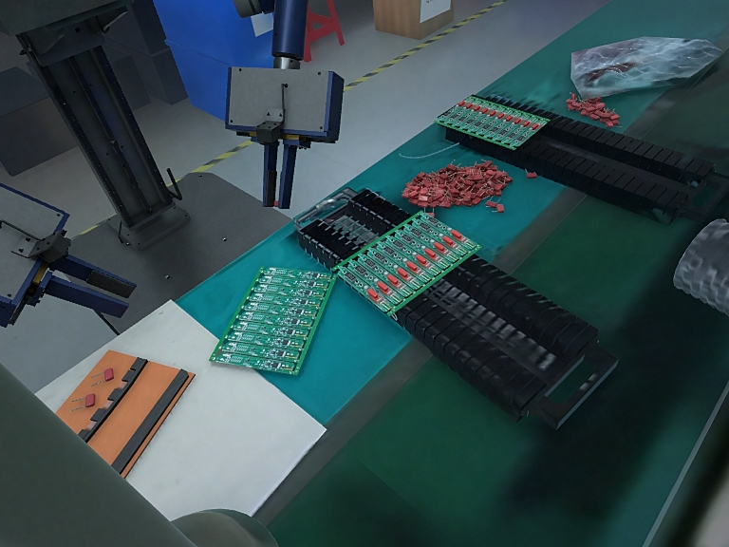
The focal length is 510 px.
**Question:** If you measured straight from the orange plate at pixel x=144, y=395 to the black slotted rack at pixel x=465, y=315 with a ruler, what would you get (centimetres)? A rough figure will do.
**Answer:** roughly 39 cm

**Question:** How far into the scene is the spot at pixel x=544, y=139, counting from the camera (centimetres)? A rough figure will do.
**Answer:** roughly 88 cm

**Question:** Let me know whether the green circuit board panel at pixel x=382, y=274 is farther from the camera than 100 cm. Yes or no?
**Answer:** no

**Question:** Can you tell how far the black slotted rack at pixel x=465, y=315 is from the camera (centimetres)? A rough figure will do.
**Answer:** roughly 63 cm

